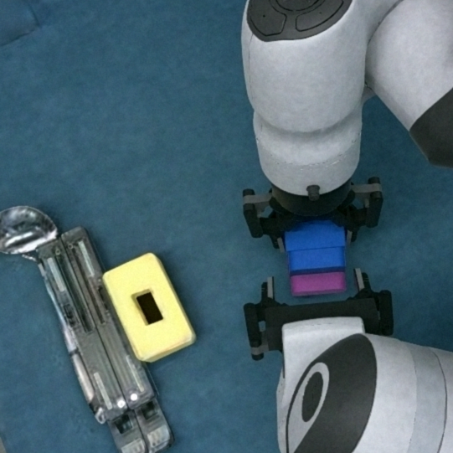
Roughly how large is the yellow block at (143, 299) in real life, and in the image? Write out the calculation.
Physical size: about 11.5 cm
Edge pixels: (127, 262), (169, 354)
Size in pixels = sqrt((169 - 127)^2 + (354 - 262)^2) = 101 px
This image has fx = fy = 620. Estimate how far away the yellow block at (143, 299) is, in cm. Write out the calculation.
Distance = focal length * physical size / size in pixels = 620 * 11.5 / 101 = 70.6 cm
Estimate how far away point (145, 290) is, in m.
0.70
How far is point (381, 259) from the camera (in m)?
0.72
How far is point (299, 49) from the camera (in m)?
0.39
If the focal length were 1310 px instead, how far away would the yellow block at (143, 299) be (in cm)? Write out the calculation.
Distance = focal length * physical size / size in pixels = 1310 * 11.5 / 101 = 149.2 cm
